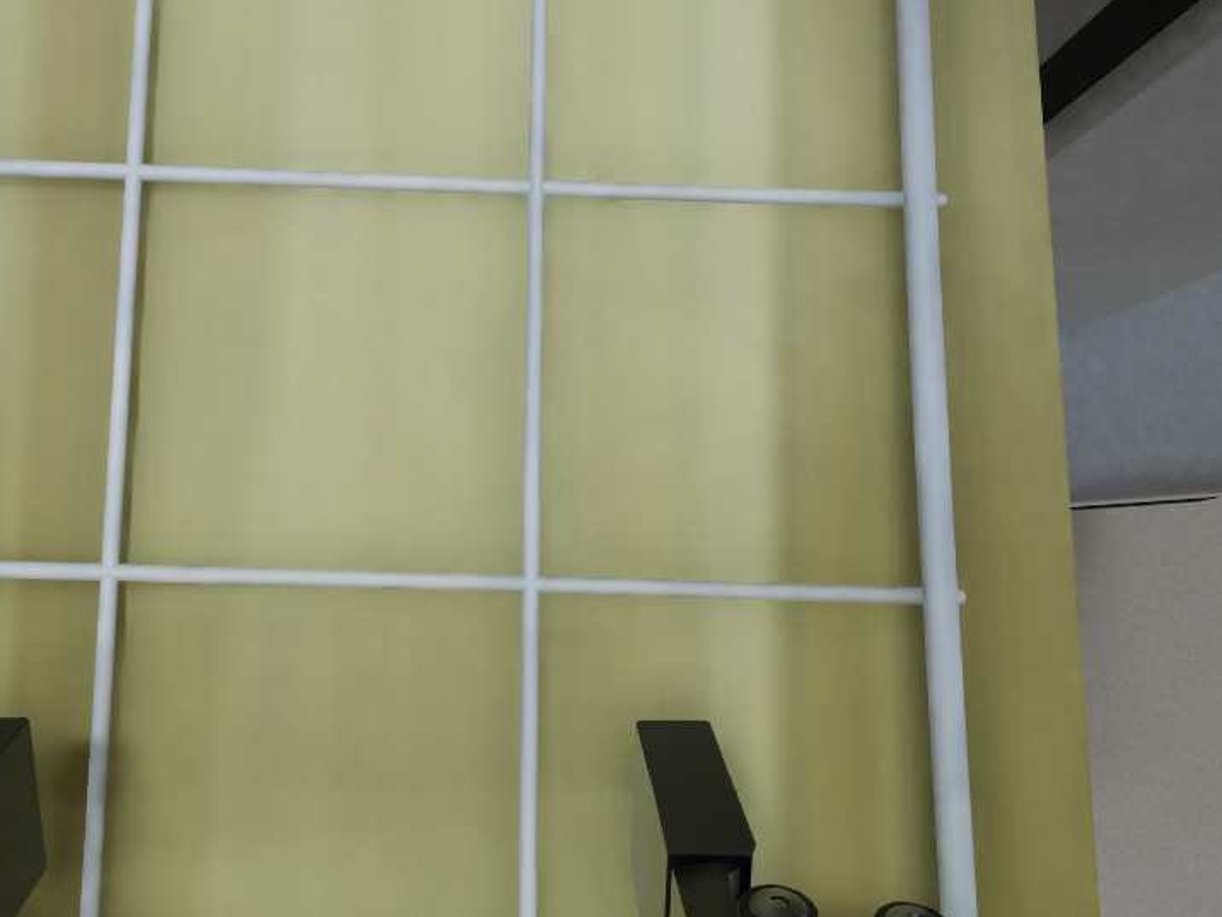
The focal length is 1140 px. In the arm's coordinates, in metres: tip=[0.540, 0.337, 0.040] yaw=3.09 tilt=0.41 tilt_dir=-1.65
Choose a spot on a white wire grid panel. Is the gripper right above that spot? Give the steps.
White wire grid panel: at (931, 338)
Where the gripper would land: (355, 779)
Gap right in the picture ≈ 0.068 m
Gap up in the picture ≈ 0.051 m
Picture right, in the arm's axes = (cos(yaw), sin(yaw)) = (cos(3.09), sin(3.09)) = (-0.999, 0.052)
Picture up, in the arm's axes = (-sin(yaw), cos(yaw)) = (-0.052, -0.999)
Move = gap right * picture right + gap up * picture up = 0.068 * (-0.999, 0.052) + 0.051 * (-0.052, -0.999) = (-0.071, -0.047) m
Goal = tip + move = (0.540, 0.337) + (-0.071, -0.047) = (0.469, 0.290) m
Length of the move = sqrt((-0.071)^2 + (-0.047)^2) = 0.085 m
Lined up (within 0.02 m)? 0.085 >= 0.02, so no
